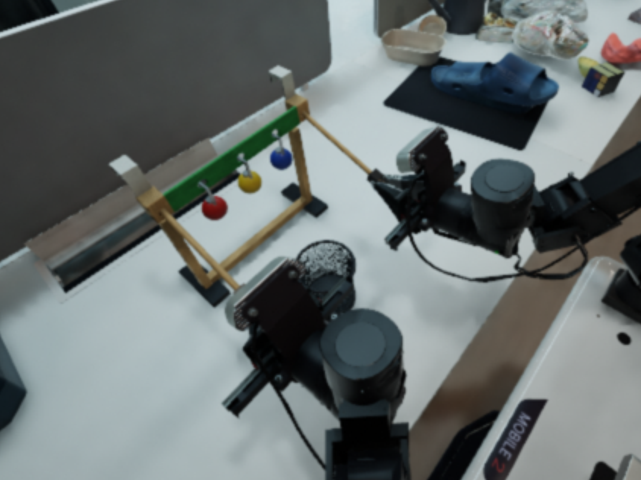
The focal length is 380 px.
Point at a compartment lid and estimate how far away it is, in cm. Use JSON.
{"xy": [105, 216], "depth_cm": 73.0}
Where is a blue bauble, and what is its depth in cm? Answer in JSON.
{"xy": [283, 157], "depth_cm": 56.5}
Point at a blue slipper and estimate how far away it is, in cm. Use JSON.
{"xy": [520, 78], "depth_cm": 87.2}
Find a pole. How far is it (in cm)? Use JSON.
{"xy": [371, 176], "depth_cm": 54.0}
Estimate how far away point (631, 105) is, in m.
0.958
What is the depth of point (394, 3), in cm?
113.3
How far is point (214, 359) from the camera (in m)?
0.567
